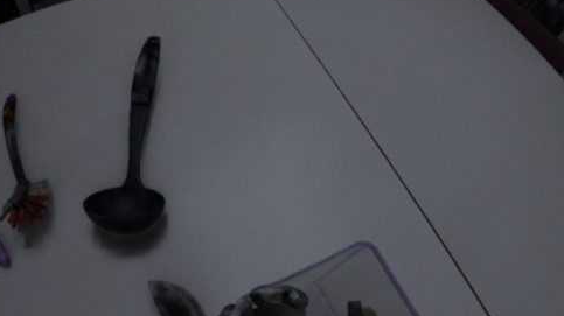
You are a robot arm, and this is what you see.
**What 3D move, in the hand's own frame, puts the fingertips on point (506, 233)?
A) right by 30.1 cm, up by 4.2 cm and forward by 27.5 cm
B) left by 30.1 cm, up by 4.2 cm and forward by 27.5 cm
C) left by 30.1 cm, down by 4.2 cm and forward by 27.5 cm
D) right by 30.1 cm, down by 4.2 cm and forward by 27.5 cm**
D

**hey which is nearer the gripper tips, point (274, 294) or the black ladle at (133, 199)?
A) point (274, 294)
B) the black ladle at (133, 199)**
A

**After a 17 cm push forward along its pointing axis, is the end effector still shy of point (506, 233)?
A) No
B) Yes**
B

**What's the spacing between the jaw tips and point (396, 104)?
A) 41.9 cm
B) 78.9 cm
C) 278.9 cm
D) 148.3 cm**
A

